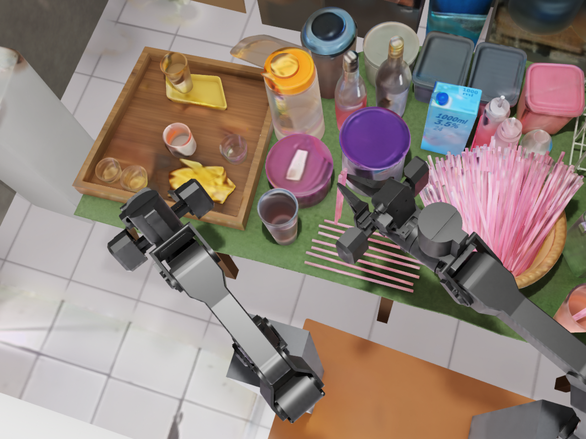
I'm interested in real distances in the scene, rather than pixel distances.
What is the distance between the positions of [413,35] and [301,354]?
2.463ft

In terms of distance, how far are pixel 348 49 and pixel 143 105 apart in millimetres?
532

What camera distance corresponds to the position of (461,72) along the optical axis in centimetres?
138.5

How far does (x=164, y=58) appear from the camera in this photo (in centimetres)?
144.9

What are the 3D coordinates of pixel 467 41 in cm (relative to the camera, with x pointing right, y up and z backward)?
(39.3, 40.1, -140.9)

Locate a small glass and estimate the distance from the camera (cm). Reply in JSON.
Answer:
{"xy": [230, 150], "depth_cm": 146.4}

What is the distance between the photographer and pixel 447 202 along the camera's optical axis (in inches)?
48.44

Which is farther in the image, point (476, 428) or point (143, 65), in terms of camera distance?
point (476, 428)

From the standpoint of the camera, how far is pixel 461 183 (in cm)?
122.6

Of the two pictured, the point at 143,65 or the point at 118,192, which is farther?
the point at 143,65

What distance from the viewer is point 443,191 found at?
1.22 m

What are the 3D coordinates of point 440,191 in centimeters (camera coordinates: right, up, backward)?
(28.1, 5.4, -119.5)

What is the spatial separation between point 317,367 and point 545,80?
939 mm

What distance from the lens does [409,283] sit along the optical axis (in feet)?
4.35

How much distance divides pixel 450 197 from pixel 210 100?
2.089ft

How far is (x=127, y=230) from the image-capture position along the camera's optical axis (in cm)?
105.4

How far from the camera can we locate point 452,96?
1.25 meters

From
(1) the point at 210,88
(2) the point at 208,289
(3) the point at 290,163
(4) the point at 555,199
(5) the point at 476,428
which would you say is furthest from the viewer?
(5) the point at 476,428
